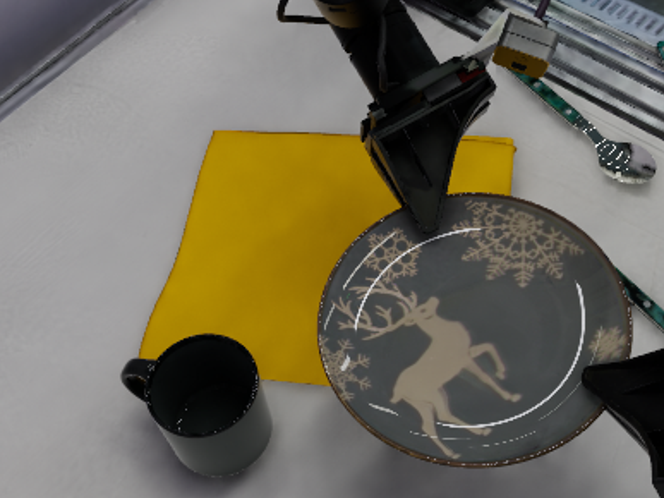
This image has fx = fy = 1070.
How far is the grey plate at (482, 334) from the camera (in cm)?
73.7
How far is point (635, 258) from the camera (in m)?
0.944
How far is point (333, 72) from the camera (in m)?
1.127
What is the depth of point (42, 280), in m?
1.032
